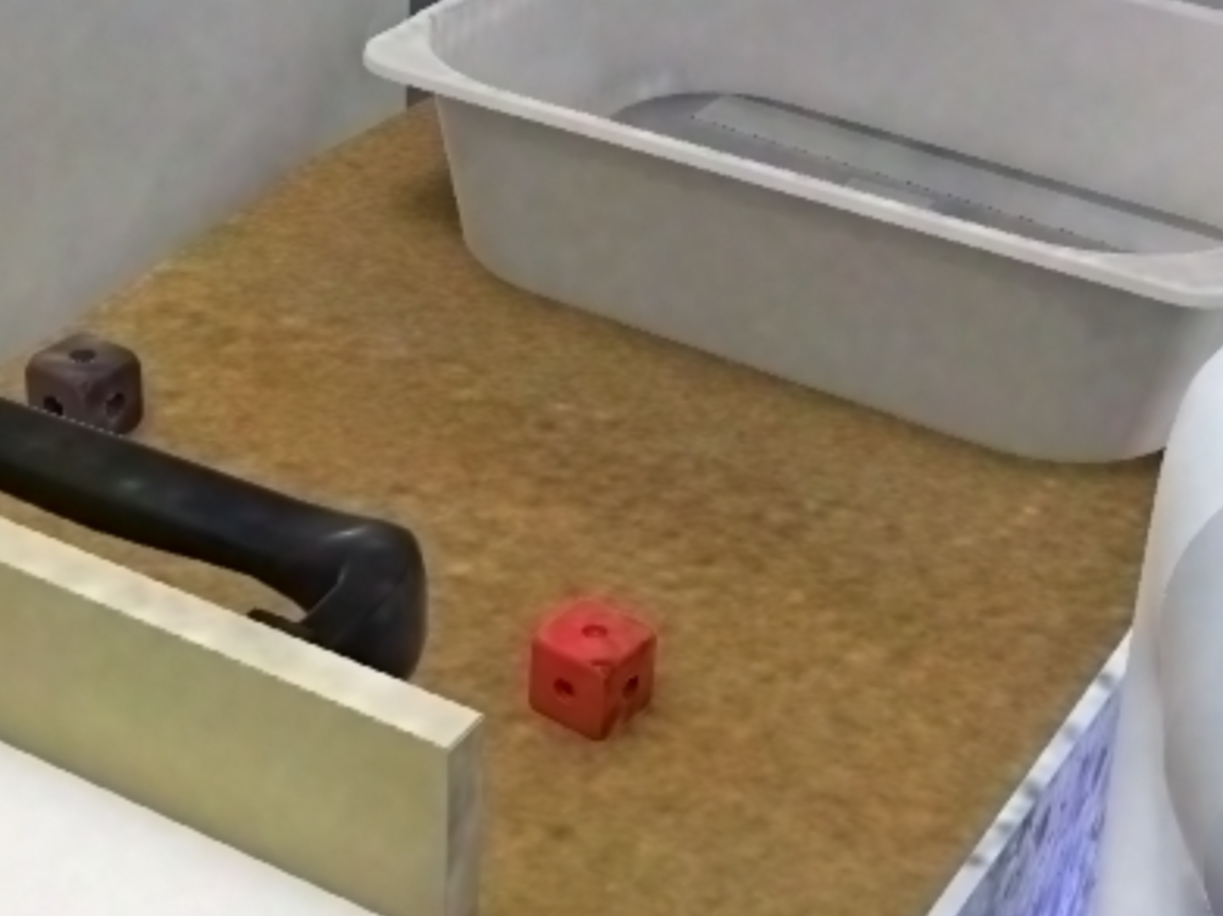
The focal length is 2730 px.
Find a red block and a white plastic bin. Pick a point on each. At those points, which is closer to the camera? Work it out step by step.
Red block: at (577, 676), depth: about 95.5 cm
White plastic bin: at (930, 117), depth: about 138.7 cm
Compare the depths: 95.5 < 138.7
Closer to the camera: red block
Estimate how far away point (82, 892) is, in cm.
70.3
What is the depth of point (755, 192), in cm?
114.6
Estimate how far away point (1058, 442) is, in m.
1.125
